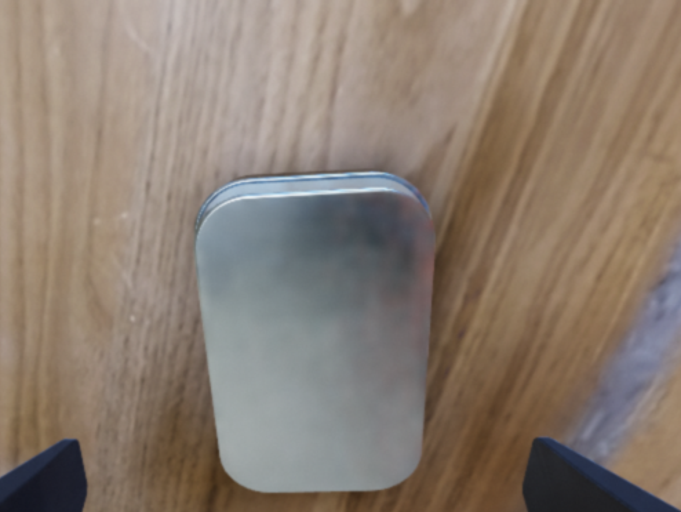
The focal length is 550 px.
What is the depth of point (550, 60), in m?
0.136
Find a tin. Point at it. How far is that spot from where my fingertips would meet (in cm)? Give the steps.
Where the fingertips would meet: at (299, 463), depth: about 11.0 cm
Tin: at (314, 392), depth: about 15.4 cm
Forward = object depth - fingertip depth = 15.4 - 11.0 = 4.4 cm
Right of the fingertips: about 0.6 cm
Down from the fingertips: about -0.5 cm
Distance = sqrt(forward^2 + right^2 + down^2) = sqrt(4.4^2 + 0.6^2 + (-0.5)^2) = 4.5 cm
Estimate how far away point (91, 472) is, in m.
0.198
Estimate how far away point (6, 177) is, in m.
0.154
